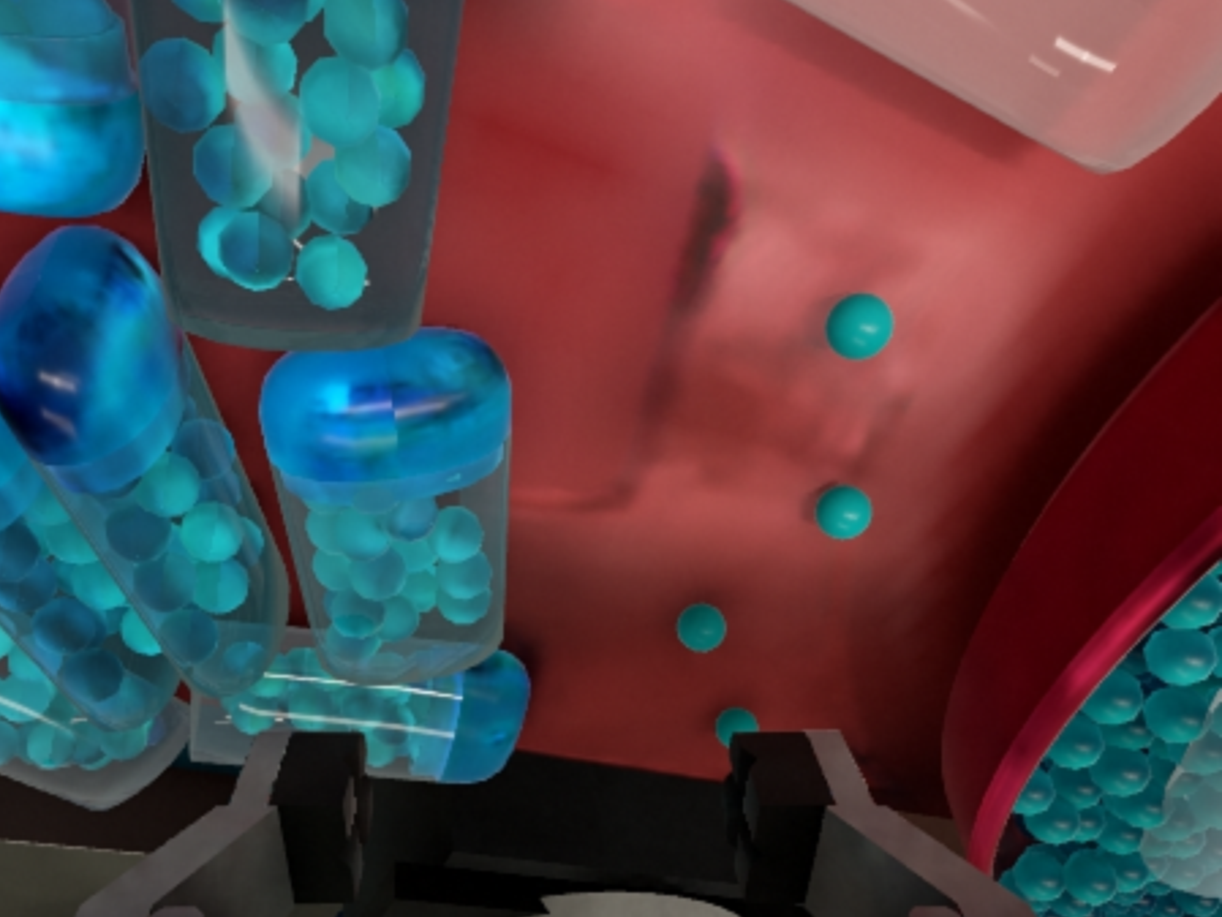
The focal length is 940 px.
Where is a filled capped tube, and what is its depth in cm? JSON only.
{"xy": [382, 551], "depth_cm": 15.4}
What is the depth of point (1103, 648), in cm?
14.3
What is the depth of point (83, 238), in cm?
12.1
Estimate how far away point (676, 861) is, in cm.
31.3
